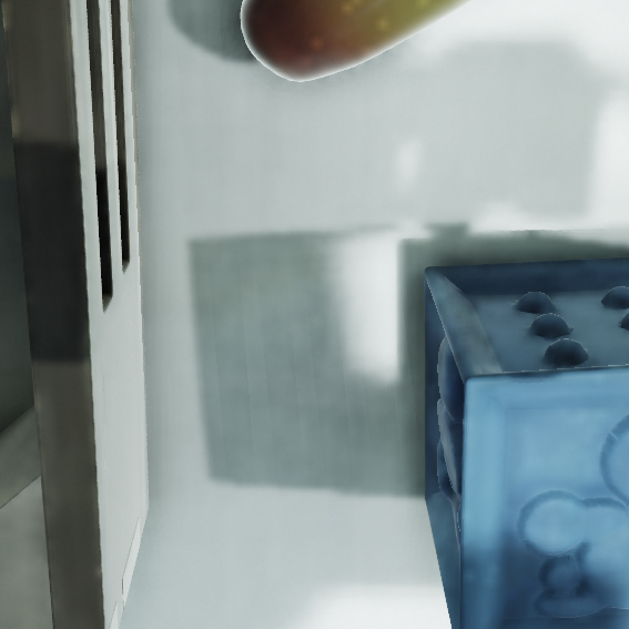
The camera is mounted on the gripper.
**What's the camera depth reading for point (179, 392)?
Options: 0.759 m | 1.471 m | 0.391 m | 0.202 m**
0.202 m

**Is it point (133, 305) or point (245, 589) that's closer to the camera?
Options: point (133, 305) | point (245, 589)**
point (133, 305)

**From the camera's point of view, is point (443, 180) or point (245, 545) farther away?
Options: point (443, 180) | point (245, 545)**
point (245, 545)

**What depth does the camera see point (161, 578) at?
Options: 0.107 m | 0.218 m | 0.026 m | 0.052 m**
0.218 m

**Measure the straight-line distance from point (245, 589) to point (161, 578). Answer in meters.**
0.019 m.

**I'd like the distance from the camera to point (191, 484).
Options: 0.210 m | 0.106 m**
0.210 m

